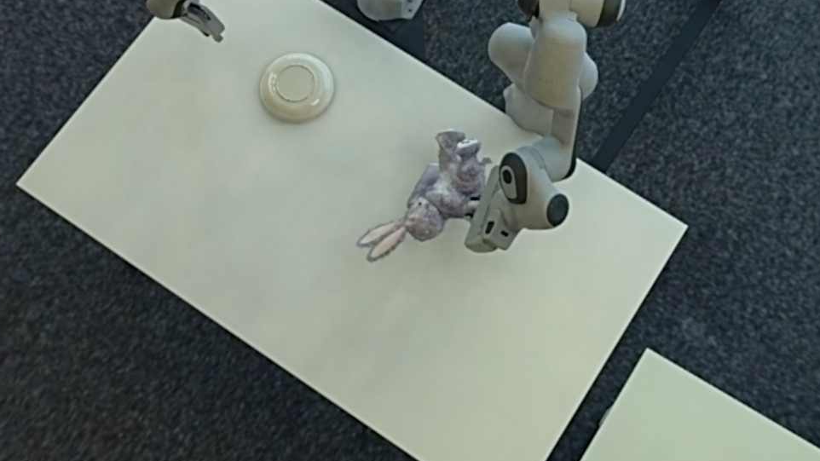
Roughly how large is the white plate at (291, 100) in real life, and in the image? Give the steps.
Physical size: about 17.8 cm
Edges: (260, 87), (333, 87)
Size in pixels = 333 - 260 = 73 px
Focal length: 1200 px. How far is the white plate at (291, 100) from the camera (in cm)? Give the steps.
Distance = focal length * physical size / size in pixels = 1200 * 17.8 / 73 = 292.6 cm
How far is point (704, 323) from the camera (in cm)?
356.0
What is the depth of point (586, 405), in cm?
347.1
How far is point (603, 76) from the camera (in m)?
3.834
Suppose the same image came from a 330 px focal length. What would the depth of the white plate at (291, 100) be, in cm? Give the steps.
Distance = focal length * physical size / size in pixels = 330 * 17.8 / 73 = 80.5 cm
